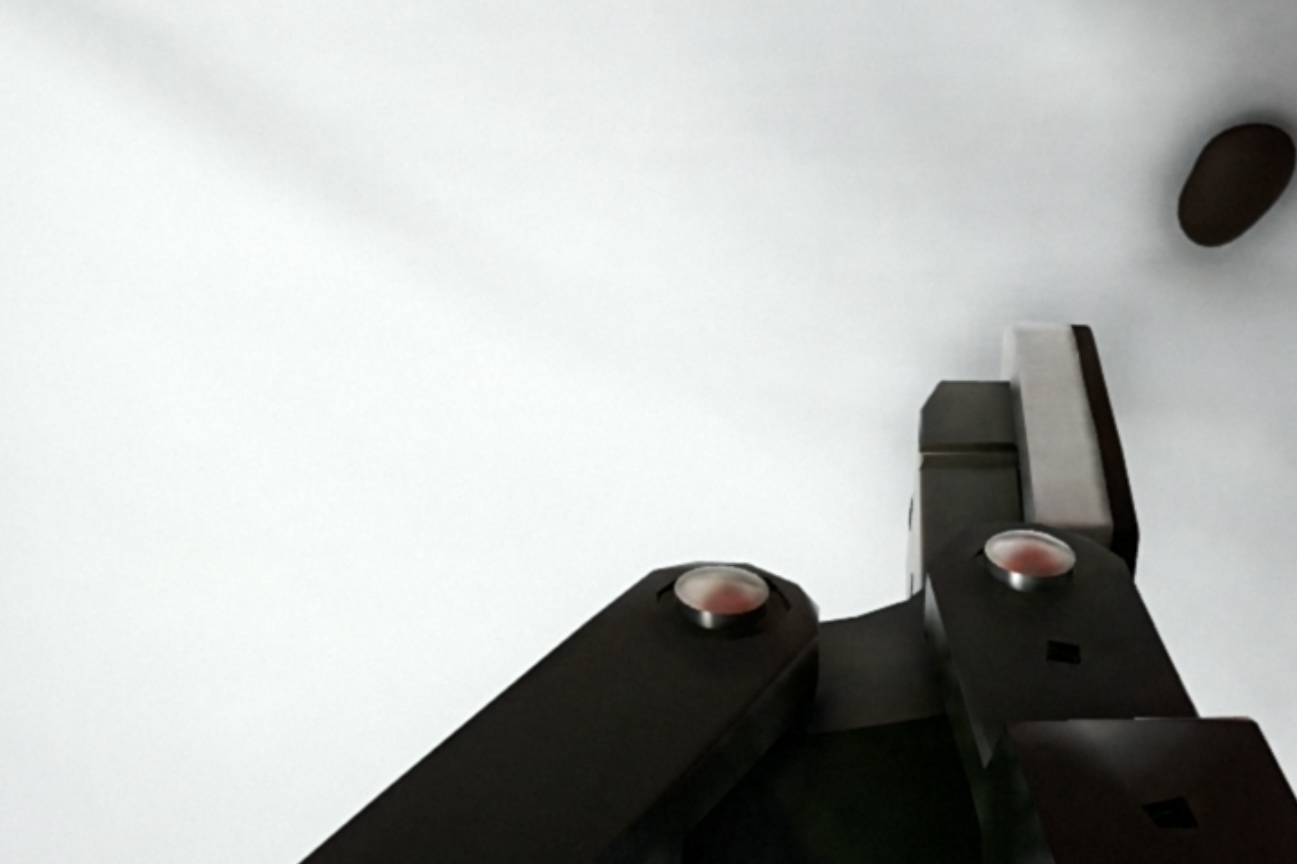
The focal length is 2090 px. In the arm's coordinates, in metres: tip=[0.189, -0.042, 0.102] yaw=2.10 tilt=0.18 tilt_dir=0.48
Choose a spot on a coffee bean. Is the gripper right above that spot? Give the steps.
Coffee bean: pixel (1220, 183)
Going straight down, the gripper lands at: (1204, 302)
Error right in the image ≈ 0.000 m
Error up in the image ≈ 0.015 m
Image right, in the arm's axes = (cos(yaw), sin(yaw)) = (cos(2.10), sin(2.10)) = (-0.505, 0.863)
Image up, in the arm's axes = (-sin(yaw), cos(yaw)) = (-0.863, -0.505)
Move = error right × image right + error up × image up = 0.000 × (-0.505, 0.863) + 0.015 × (-0.863, -0.505) = (-0.013, -0.008) m
Goal = tip + move = (0.189, -0.042) + (-0.013, -0.008) = (0.176, -0.050) m
Distance to move = √((-0.013)² + (-0.008)²) = 0.015 m
Lined up (within 0.02 m)? 0.015 < 0.02, so yes
